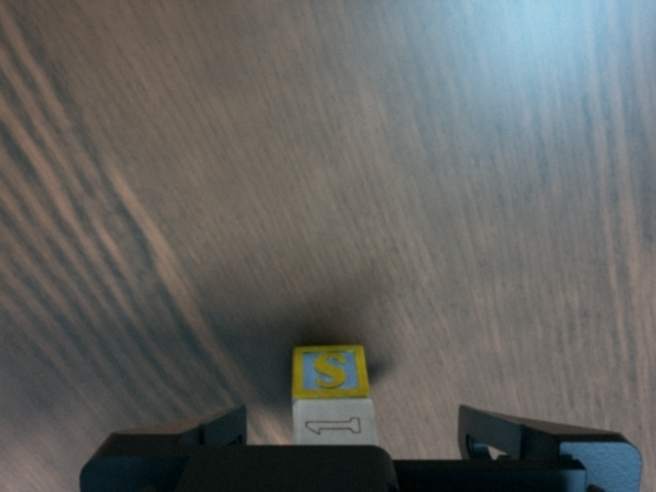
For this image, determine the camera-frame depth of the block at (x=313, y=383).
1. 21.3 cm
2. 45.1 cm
1

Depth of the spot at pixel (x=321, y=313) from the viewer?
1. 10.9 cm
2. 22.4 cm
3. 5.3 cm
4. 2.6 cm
2

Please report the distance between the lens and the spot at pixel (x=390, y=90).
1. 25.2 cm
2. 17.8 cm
2

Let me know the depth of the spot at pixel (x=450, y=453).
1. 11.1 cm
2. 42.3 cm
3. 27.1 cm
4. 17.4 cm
3

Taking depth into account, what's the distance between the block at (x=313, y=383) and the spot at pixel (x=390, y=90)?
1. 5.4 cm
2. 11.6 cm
2

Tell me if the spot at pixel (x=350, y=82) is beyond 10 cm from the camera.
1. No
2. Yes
2

